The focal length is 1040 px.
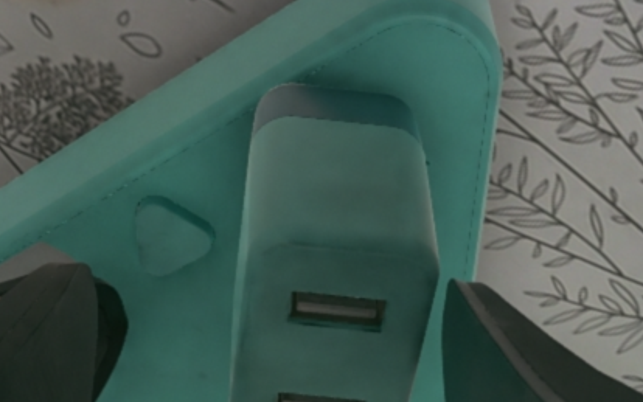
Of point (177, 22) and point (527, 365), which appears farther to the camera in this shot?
point (177, 22)

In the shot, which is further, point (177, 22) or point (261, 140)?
point (177, 22)

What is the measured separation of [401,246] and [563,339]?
11.0 centimetres

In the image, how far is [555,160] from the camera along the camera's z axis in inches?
8.28

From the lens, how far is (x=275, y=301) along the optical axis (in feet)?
0.453

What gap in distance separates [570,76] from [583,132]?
0.012m

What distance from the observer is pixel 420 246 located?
0.136 m

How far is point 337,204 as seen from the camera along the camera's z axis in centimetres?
14.0

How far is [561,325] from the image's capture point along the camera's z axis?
231 mm

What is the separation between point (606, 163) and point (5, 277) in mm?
119

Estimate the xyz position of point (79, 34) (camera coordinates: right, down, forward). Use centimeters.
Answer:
(-5.1, -3.5, 21.6)

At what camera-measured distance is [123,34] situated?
21.4cm

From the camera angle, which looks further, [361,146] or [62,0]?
[62,0]

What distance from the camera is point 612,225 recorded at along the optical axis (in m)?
0.216

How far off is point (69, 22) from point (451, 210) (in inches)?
3.55

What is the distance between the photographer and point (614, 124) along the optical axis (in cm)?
20.4

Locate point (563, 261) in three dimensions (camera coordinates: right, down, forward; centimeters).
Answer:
(5.1, 1.3, 22.2)
